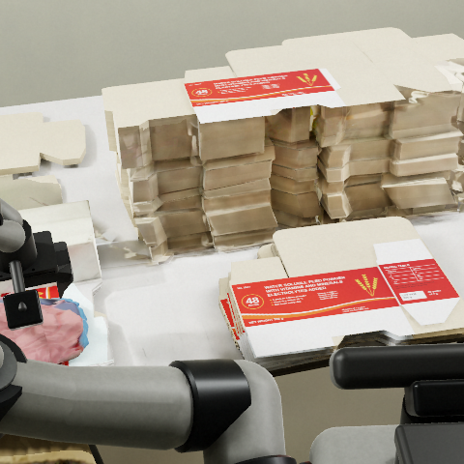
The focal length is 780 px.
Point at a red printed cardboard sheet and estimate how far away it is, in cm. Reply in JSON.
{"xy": [360, 275], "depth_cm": 118.2}
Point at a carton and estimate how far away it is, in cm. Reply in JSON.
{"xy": [273, 70], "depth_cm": 131.7}
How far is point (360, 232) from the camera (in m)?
1.268
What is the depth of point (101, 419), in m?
0.692
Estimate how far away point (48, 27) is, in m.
2.193
